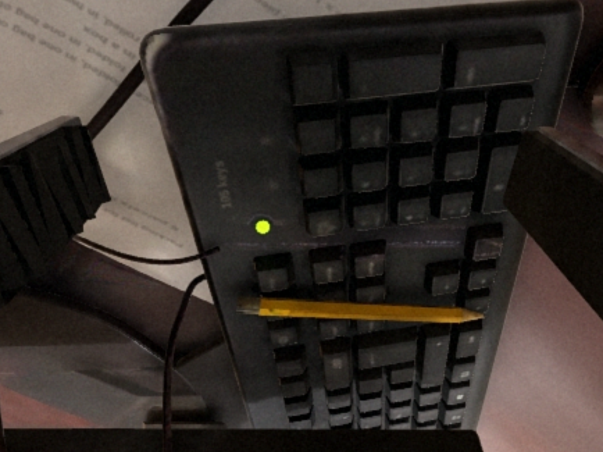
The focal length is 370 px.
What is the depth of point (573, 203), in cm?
6.6
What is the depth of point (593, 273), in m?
0.060
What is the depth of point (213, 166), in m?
0.140
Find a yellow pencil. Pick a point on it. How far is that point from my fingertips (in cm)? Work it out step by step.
Where the fingertips would meet: at (309, 163), depth ≈ 8.6 cm
Yellow pencil: at (277, 306), depth ≈ 16.3 cm
Ahead = object depth - fingertip depth = 16.3 - 8.6 = 7.7 cm
Right of the fingertips ≈ -1.8 cm
Down from the fingertips ≈ 5.7 cm
Distance = sqrt(ahead^2 + right^2 + down^2) = sqrt(7.7^2 + (-1.8)^2 + 5.7^2) = 9.7 cm
